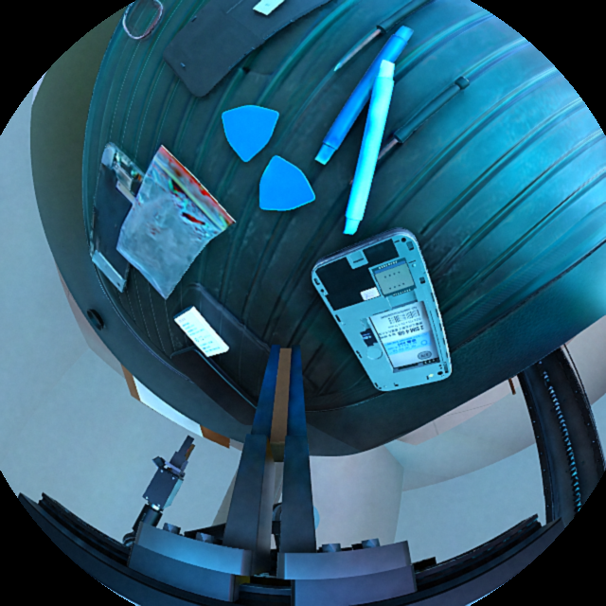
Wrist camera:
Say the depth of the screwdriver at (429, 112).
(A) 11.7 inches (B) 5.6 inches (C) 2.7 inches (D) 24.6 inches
C
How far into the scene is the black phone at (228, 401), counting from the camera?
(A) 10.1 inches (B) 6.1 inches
A
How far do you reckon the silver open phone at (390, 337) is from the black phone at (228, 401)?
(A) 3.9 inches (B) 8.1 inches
B
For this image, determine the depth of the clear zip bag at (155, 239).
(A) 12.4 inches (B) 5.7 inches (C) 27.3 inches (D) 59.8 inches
B
